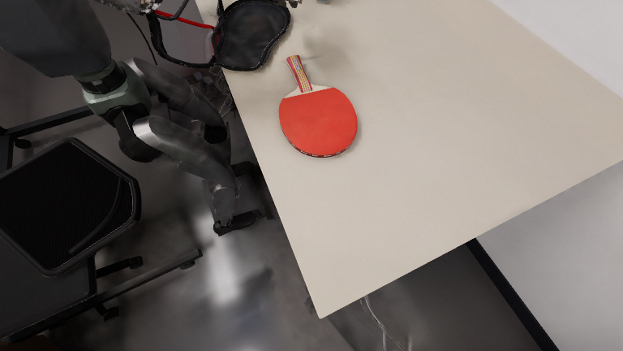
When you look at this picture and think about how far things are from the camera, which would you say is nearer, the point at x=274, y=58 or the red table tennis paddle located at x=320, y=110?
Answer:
red table tennis paddle located at x=320, y=110
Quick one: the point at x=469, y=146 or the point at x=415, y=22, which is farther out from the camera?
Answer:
point at x=415, y=22
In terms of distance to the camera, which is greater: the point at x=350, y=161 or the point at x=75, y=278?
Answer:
point at x=75, y=278
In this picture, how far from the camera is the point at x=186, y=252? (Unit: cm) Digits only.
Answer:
107.4
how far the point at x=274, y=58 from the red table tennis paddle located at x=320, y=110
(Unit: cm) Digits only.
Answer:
19.7
